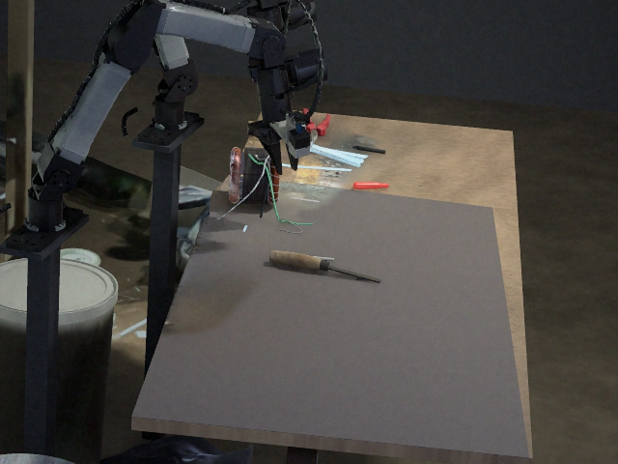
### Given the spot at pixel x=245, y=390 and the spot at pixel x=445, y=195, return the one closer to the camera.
spot at pixel x=245, y=390

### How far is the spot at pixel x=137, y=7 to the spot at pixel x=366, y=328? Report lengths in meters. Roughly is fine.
0.7

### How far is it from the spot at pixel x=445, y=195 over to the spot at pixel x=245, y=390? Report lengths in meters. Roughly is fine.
1.0

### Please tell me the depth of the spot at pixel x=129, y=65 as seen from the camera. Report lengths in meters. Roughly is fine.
3.3

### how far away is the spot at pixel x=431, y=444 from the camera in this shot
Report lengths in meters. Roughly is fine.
2.8

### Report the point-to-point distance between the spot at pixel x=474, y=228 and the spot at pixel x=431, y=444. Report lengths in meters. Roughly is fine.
0.9

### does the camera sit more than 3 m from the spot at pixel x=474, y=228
Yes

